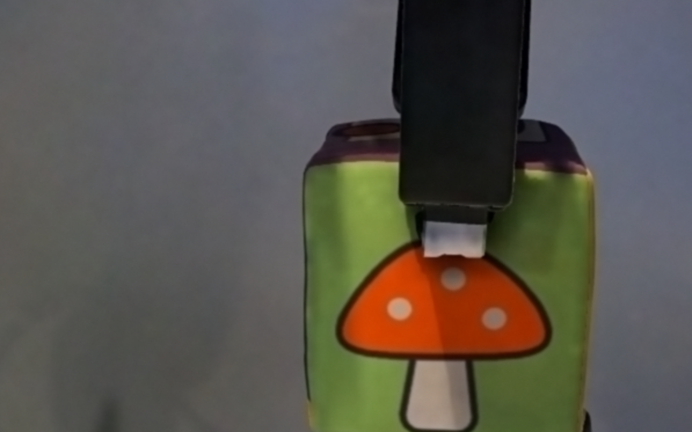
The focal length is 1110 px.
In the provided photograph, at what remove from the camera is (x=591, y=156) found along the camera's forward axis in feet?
3.422

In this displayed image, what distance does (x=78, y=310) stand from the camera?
132.1cm

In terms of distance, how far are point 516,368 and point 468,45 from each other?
0.096 m

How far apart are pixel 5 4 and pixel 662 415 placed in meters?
0.835

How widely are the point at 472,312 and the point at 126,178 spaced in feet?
3.258

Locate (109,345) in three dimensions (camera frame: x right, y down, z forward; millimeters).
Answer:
(-283, 156, 1316)

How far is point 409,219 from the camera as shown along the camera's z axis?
29.3 cm

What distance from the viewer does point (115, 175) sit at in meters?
1.251

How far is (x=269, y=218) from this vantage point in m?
1.190

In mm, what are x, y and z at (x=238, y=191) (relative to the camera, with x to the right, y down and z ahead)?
(-117, -26, 1196)

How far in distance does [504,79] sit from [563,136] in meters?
0.098

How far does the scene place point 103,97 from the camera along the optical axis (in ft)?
4.038

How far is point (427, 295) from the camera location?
0.971 ft

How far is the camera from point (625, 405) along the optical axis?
1.092m

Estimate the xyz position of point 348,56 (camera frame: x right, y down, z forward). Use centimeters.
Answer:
(0.2, -15.9, 110.9)

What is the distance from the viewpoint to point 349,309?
0.986ft
